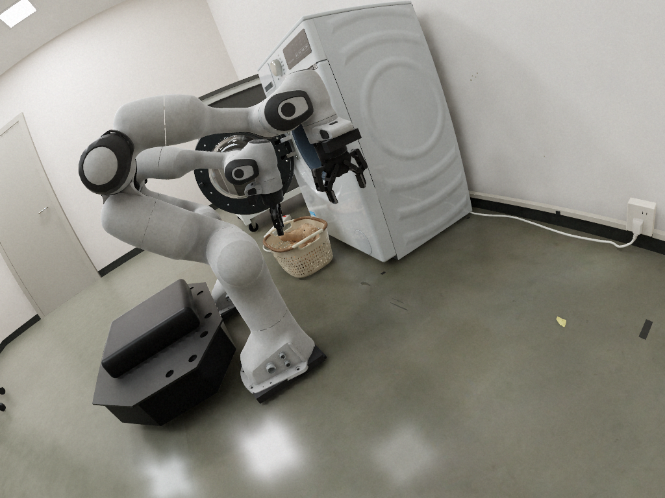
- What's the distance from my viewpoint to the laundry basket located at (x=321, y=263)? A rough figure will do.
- 51 in.
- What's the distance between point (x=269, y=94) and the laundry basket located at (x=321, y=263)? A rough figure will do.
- 30 in.
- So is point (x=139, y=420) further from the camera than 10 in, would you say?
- Yep.
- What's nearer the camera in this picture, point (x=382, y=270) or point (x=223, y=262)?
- Point (x=223, y=262).
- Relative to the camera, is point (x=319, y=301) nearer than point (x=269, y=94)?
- Yep.
